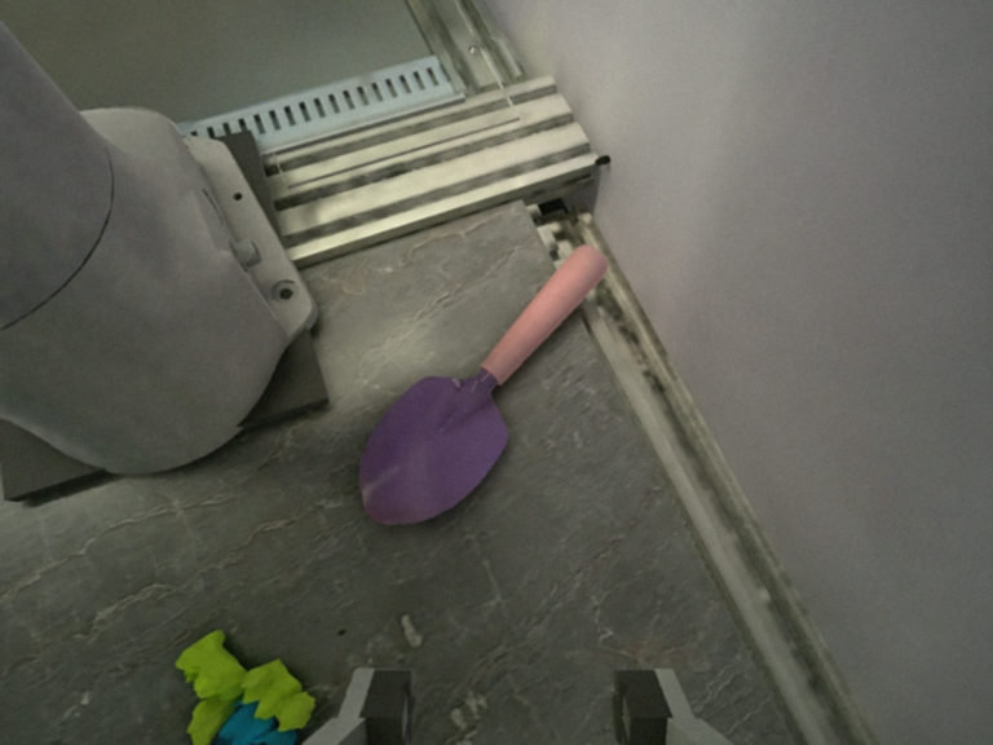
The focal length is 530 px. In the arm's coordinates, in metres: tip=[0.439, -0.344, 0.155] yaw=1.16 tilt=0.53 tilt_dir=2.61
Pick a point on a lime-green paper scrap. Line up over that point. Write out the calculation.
Lime-green paper scrap: at (260, 682)
Spot straight below the gripper: (484, 617)
Gap right in the picture ≈ -0.108 m
Gap up in the picture ≈ -0.026 m
Picture right, in the arm's axes = (cos(yaw), sin(yaw)) = (cos(1.16), sin(1.16)) = (0.399, 0.917)
Picture up, in the arm's axes = (-sin(yaw), cos(yaw)) = (-0.917, 0.399)
Move = gap right × picture right + gap up × picture up = -0.108 × (0.399, 0.917) + (-0.026) × (-0.917, 0.399) = (-0.019, -0.109) m
New position = tip + move = (0.439, -0.344) + (-0.019, -0.109) = (0.420, -0.453) m
Distance to move = √((-0.019)² + (-0.109)²) = 0.111 m
Lined up before moving (within 0.02 m)? 0.111 ≥ 0.02, so no
